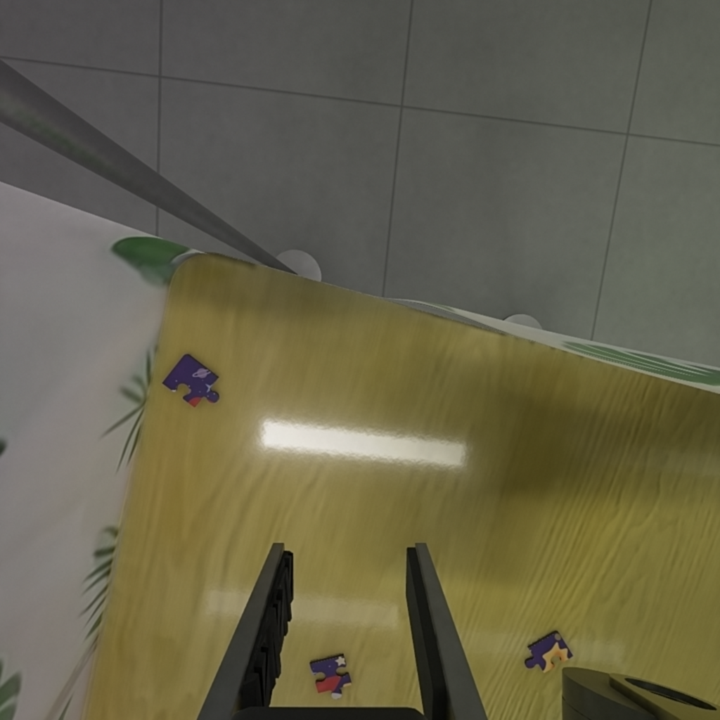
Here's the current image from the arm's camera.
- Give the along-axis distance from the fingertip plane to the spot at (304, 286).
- 6.8 inches
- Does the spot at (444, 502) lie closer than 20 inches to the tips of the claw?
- yes
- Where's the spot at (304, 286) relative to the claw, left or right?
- left
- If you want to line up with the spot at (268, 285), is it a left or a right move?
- left
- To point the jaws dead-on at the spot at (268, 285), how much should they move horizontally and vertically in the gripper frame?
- left: 2.5 inches, up: 4.0 inches
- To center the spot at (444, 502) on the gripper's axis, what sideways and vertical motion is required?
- right: 2.9 inches, down: 3.0 inches
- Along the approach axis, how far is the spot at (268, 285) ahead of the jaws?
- 6.8 inches
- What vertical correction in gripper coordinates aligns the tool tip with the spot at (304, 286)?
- up: 3.9 inches
